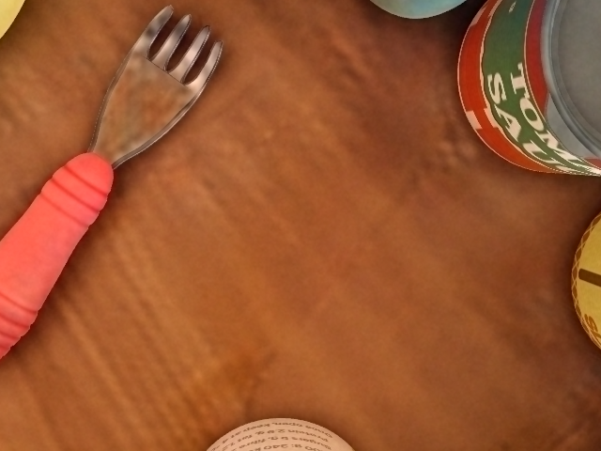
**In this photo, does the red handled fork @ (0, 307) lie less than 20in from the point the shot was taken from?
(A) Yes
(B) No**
A

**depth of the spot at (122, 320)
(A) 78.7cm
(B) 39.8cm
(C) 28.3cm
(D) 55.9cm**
C

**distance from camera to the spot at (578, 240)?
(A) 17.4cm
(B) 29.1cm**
B

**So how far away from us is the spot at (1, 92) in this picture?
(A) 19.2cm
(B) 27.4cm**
B

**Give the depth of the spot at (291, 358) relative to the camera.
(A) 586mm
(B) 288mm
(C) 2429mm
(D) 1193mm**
B

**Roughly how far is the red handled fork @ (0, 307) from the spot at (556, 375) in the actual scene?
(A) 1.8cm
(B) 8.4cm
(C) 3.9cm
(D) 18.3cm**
D

